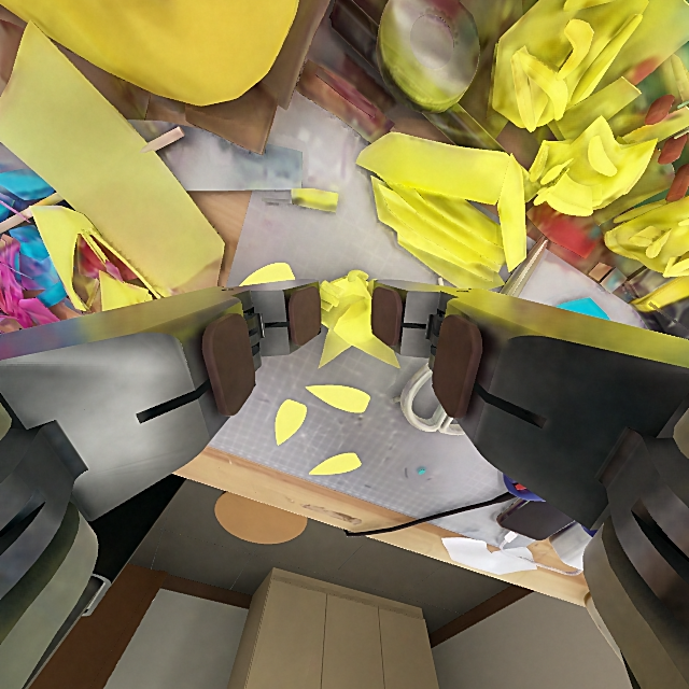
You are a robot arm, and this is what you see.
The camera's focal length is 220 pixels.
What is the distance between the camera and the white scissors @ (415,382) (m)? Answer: 0.176 metres
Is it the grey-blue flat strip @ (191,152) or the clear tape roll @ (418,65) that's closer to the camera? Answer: The clear tape roll
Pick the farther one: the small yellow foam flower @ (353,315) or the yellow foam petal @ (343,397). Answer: The yellow foam petal
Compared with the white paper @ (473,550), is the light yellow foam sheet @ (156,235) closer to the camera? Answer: Yep
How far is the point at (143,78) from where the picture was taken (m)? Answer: 0.114 metres
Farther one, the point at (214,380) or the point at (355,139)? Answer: The point at (355,139)
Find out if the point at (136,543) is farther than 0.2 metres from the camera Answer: Yep
